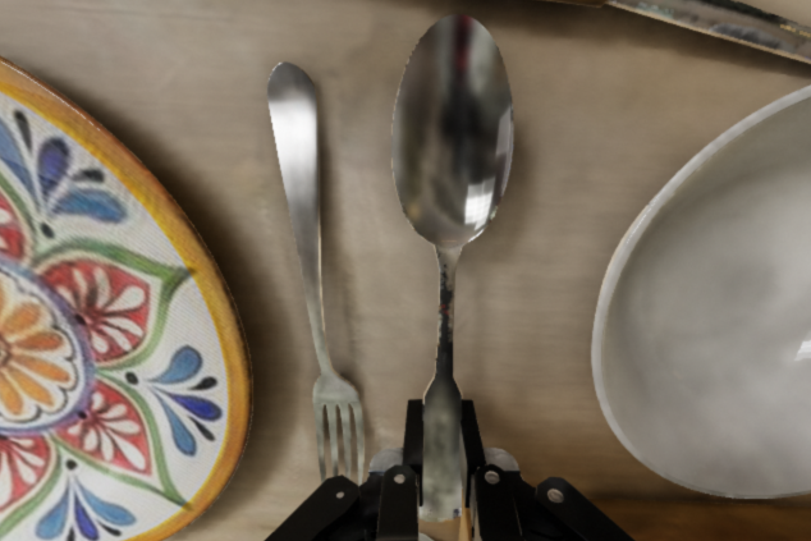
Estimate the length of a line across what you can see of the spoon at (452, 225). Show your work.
Real size ≈ 19.1 cm
Edges: (452, 14), (452, 520)
Apparent size = 520 - 14 = 506 px
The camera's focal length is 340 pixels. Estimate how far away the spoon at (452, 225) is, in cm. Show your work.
Distance from the camera = focal length · real size / apparent size = 340 · 19.1 / 506 = 12.8 cm
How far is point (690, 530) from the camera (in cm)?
18.3
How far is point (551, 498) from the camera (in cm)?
10.3
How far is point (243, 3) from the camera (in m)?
0.126
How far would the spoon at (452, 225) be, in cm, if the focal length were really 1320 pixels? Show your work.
Distance from the camera = focal length · real size / apparent size = 1320 · 19.1 / 506 = 49.8 cm
